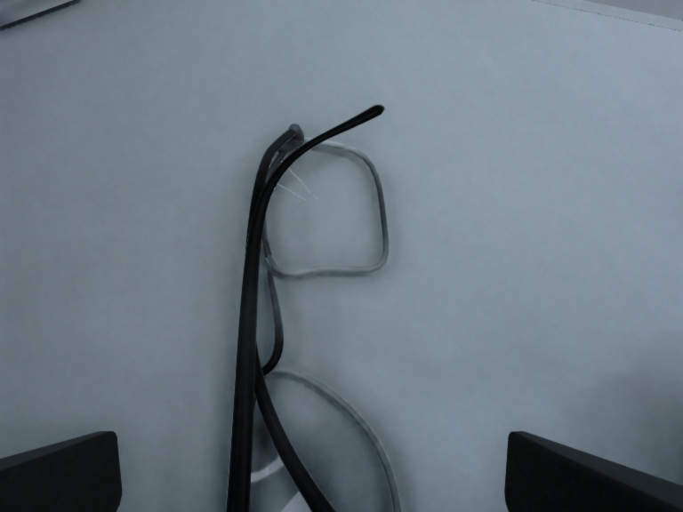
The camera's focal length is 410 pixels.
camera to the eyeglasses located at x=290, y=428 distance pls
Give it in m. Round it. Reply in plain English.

Looking through the camera, the eyeglasses located at x=290, y=428 is about 0.11 metres away.

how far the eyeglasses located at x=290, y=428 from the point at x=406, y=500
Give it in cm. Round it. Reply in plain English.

A string stretched from the eyeglasses located at x=290, y=428 to the point at x=406, y=500 would measure 4 centimetres.

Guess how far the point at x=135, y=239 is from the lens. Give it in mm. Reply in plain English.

From the lens, the point at x=135, y=239 is about 147 millimetres away.

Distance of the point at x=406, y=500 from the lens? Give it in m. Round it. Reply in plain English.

From where the picture was taken, the point at x=406, y=500 is about 0.11 metres away.

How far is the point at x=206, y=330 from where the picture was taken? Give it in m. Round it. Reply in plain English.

Measured from the camera, the point at x=206, y=330 is 0.13 metres away.

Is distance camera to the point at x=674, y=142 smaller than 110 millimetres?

no

